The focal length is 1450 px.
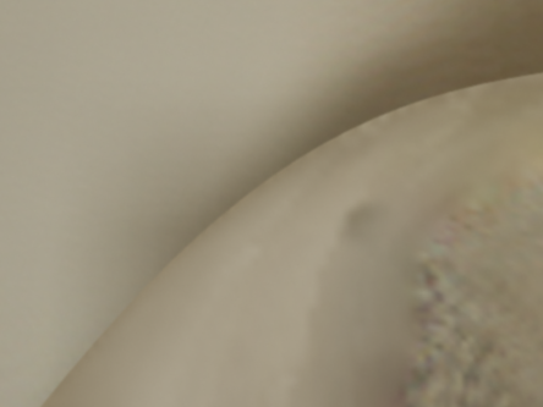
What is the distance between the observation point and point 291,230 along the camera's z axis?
0.427 ft

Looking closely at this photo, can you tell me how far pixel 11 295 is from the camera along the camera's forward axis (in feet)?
0.835

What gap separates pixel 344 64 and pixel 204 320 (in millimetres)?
138

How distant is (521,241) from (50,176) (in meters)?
0.142

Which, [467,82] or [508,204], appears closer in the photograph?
[508,204]

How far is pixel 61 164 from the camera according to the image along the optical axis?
0.258m

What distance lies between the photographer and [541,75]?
15.4 cm

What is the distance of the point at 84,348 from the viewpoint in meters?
0.252

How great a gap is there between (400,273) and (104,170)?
0.457 feet

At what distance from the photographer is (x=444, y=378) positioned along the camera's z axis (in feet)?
0.384

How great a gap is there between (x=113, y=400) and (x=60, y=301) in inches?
5.18

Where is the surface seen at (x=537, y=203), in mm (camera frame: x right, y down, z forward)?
(25, 0, 133)

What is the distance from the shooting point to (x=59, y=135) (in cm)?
25.9

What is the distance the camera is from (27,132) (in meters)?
0.260

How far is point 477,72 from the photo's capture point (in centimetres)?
25.4

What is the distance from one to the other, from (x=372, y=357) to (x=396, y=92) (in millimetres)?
143

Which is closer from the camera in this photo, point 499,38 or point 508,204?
point 508,204

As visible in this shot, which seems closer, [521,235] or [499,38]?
[521,235]

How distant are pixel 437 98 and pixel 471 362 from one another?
3.8 centimetres

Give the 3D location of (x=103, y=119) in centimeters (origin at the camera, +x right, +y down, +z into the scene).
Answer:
(-3.0, -1.5, 25.9)

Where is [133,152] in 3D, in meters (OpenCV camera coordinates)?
(-0.024, -0.009, 0.257)
